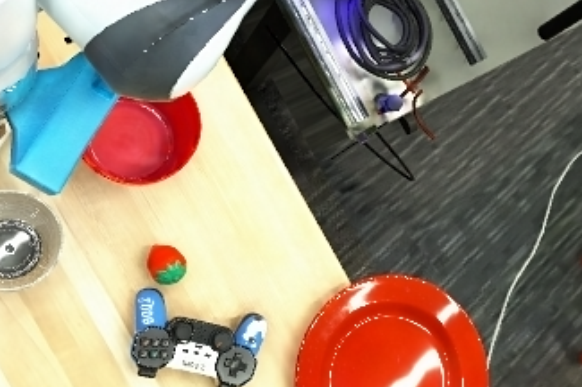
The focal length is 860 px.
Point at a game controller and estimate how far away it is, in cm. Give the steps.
Pixel: (226, 350)
Edges: (134, 329), (257, 358)
Apparent size = √((257 − 134)² + (358 − 329)²) = 126 px
Real size ≈ 13.9 cm
Distance from the camera = focal length × real size / apparent size = 860 × 13.9 / 126 = 94.9 cm
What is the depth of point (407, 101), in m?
1.42
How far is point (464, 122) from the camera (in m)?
2.35
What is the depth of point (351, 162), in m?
2.19
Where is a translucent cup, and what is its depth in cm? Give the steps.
Pixel: (22, 226)
Edges: (8, 191), (8, 288)
Apparent size = 288 − 191 = 97 px
Real size ≈ 9.4 cm
Distance from the camera = focal length × real size / apparent size = 860 × 9.4 / 97 = 83.3 cm
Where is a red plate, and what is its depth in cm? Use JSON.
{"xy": [368, 359], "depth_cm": 107.3}
